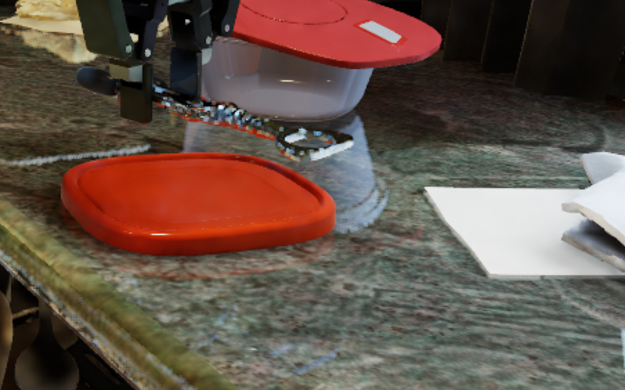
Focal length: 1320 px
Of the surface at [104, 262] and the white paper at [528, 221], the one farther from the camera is the white paper at [528, 221].
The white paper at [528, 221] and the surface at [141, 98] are 26.4 cm apart.
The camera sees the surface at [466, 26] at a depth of 129.5 cm.
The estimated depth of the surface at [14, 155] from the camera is 93.2 cm.
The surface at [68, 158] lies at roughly 93.5 cm from the camera.
